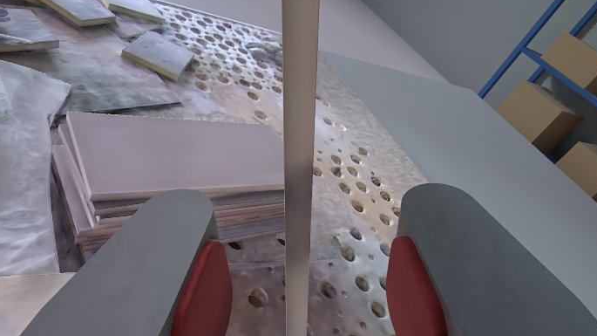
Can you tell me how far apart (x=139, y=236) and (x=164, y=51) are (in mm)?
766

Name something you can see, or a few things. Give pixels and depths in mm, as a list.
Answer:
- grey rectangular slab [152, 51]: 774 mm

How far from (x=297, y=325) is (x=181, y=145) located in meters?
0.350

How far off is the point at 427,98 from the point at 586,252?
652mm

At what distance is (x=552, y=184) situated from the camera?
4.447ft

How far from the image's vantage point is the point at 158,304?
84 millimetres

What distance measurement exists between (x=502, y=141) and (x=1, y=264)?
1466 millimetres

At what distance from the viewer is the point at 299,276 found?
0.170 meters

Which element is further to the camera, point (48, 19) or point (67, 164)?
point (48, 19)

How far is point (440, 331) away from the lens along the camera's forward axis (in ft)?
0.268

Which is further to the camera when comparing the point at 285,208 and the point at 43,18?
the point at 43,18

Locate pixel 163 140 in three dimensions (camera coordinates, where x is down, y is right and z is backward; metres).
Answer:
(-0.032, -0.156, -0.489)

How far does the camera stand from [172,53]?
2.635 feet

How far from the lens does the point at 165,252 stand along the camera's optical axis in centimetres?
9.5

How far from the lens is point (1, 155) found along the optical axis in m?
0.423

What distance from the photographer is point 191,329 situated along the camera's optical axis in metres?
0.088

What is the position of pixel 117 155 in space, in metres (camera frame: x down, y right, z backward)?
(-0.013, -0.187, -0.438)
